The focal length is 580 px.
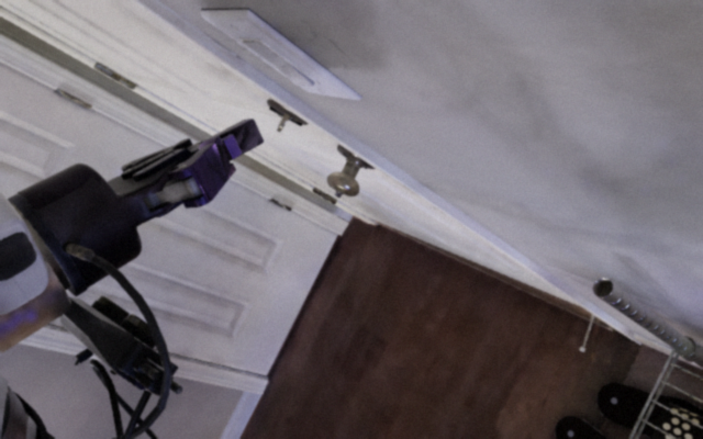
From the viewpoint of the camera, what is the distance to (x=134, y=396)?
189.7 cm

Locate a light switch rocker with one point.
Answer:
(287, 69)

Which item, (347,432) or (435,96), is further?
(347,432)

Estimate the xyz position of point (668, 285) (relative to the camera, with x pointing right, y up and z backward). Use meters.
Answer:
(0.349, -0.073, -0.636)

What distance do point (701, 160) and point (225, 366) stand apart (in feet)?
6.548

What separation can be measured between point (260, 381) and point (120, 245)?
1.934 m

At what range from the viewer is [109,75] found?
4.639 ft

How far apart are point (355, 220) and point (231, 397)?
0.809 m

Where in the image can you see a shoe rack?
[640,311]

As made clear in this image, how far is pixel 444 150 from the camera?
529mm

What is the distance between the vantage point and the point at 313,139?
36.70 inches

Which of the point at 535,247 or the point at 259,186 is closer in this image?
the point at 535,247

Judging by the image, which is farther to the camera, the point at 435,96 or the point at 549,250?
the point at 549,250

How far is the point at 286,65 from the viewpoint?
470 millimetres

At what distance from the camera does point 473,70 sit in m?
0.322

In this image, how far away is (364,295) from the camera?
6.724 ft

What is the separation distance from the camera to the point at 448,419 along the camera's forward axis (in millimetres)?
1655

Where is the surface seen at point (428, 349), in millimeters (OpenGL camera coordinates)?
(239, -403, -1786)

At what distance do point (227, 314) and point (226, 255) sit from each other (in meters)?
0.223
